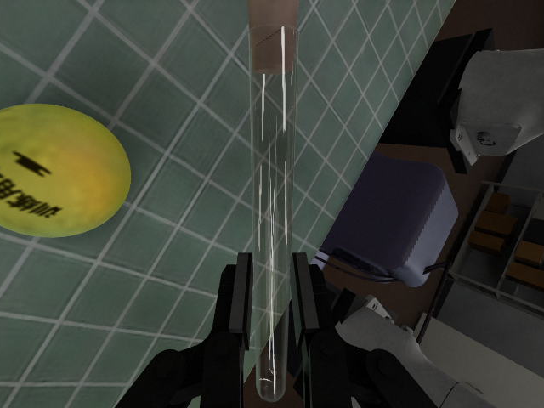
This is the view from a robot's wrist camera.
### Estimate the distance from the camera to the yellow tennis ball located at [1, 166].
about 10 centimetres

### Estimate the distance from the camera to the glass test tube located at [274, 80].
about 9 centimetres

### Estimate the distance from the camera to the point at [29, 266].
about 16 centimetres

